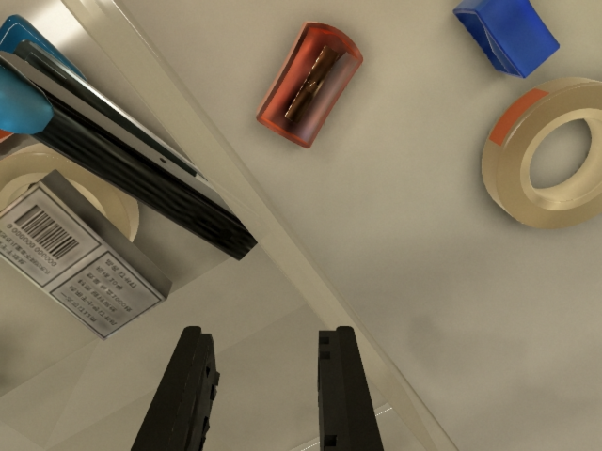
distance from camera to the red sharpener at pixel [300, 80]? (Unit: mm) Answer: 128 millimeters
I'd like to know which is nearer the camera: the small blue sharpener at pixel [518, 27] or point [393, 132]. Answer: the small blue sharpener at pixel [518, 27]
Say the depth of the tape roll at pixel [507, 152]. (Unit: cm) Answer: 14 centimeters
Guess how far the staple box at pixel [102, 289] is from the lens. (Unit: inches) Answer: 5 inches
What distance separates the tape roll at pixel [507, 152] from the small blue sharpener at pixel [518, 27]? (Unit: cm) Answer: 4 centimeters
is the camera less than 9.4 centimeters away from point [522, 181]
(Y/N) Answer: N
